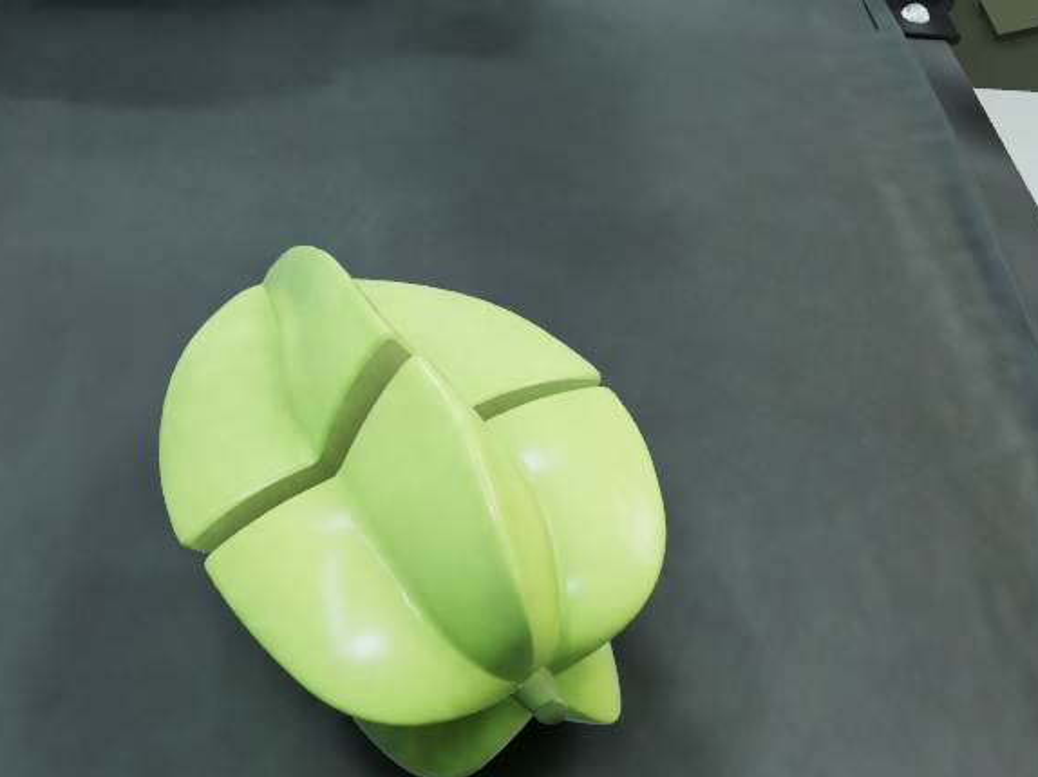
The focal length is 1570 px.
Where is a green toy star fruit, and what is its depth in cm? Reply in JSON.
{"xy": [445, 548], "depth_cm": 15.6}
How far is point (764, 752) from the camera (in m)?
0.191
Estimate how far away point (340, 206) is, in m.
0.258
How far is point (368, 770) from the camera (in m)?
0.181
